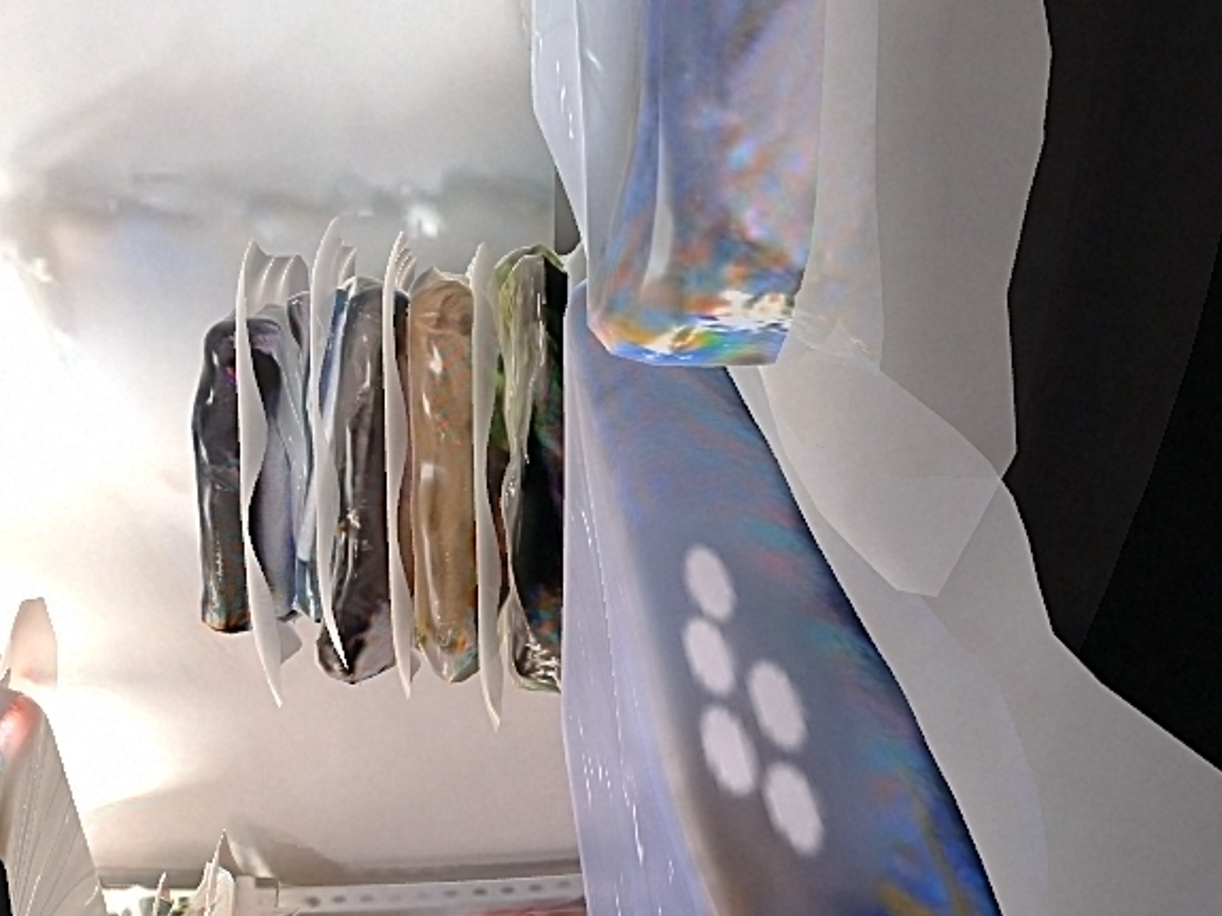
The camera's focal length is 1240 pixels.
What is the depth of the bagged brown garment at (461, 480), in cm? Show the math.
Physical size ~ 17.5 cm
Edge pixels: (458, 274), (464, 679)
Apparent size = sqrt((464 - 458)**2 + (679 - 274)**2) = 405 px
Distance from the camera = focal length * physical size / apparent size = 1240 * 17.5 / 405 = 53.6 cm
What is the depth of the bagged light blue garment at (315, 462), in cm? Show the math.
Physical size ~ 17.3 cm
Edge pixels: (312, 618), (321, 240)
Apparent size = sqrt((321 - 312)**2 + (618 - 240)**2) = 378 px
Distance from the camera = focal length * physical size / apparent size = 1240 * 17.3 / 378 = 56.8 cm
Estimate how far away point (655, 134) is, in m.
0.194
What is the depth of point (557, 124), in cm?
30.5
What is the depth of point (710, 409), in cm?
22.6
